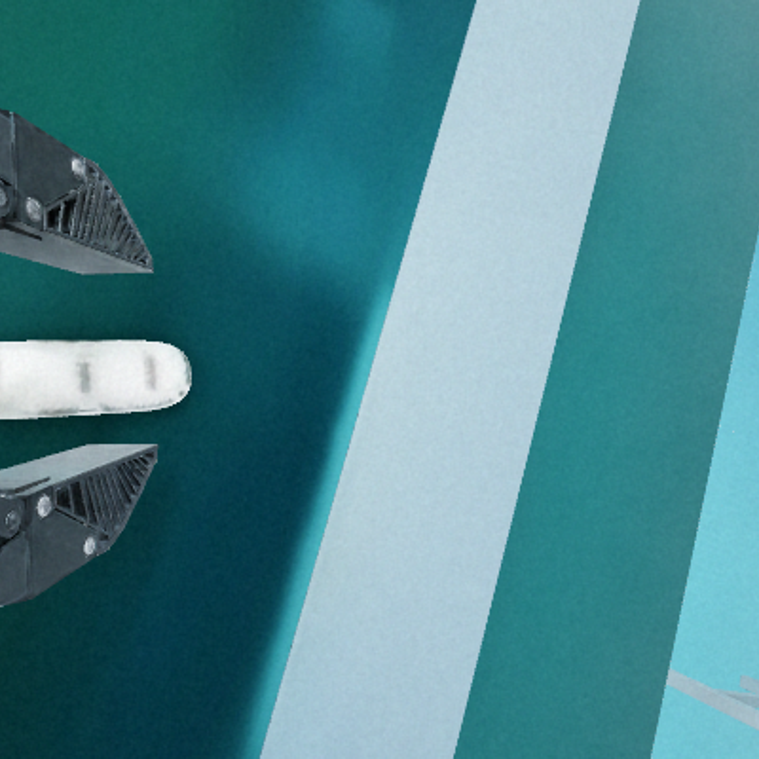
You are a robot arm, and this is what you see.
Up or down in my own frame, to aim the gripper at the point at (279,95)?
For pointing at the point at (279,95), the required vertical shift in the gripper's frame is up.
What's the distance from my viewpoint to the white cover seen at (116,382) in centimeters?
Depth: 24.7 centimeters.
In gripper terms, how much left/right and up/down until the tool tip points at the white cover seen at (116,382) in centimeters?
Needs 2.9 centimeters to the left and 0.5 centimeters down to point at the white cover seen at (116,382).
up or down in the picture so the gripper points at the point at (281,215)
Shift up, then it points at the point at (281,215).
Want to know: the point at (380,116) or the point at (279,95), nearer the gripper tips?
Go with the point at (279,95).
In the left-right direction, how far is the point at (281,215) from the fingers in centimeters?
From here, 3.6 centimeters to the right.
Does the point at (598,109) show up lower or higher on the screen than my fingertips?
In the photo, the point at (598,109) appears higher than the fingertips.
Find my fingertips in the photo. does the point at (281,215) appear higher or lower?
The point at (281,215) is higher in the photo.
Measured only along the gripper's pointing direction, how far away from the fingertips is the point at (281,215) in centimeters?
Roughly 9.9 centimeters.
